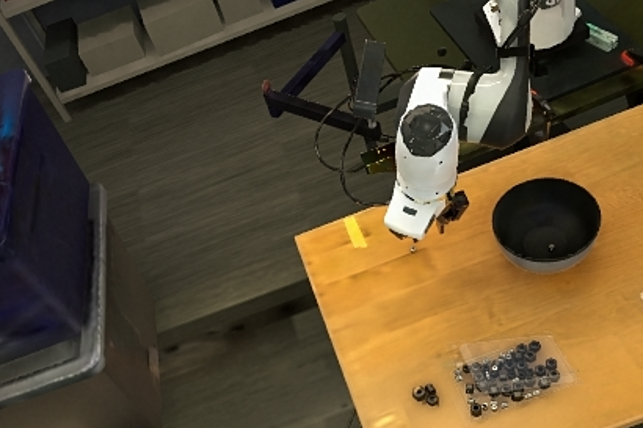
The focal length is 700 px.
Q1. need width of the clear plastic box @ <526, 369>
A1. 11.3 cm

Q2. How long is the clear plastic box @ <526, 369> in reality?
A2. 18.9 cm

